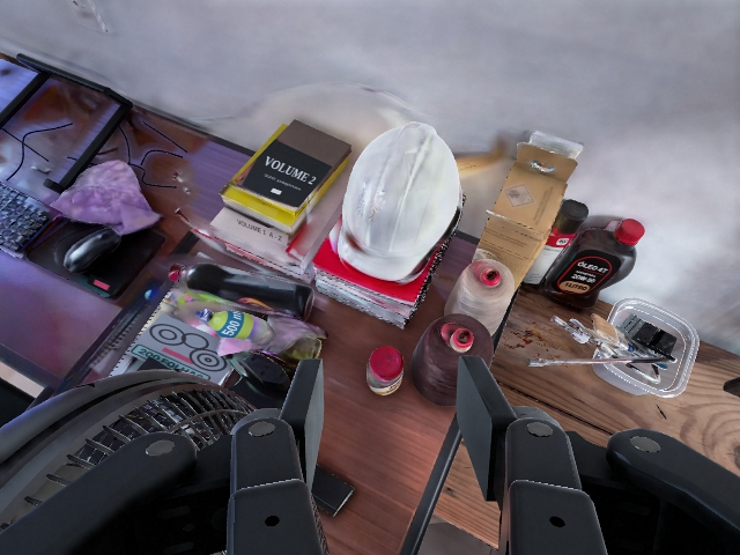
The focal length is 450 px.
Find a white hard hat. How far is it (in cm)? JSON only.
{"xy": [384, 228], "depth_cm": 70.6}
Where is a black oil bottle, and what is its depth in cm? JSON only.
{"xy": [586, 278], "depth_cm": 91.0}
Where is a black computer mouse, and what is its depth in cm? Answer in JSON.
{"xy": [106, 242], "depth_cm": 95.5}
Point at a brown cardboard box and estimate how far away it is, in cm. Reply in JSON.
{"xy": [525, 212], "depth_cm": 76.0}
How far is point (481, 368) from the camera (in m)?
0.124
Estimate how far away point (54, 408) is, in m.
0.234
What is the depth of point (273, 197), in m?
0.881
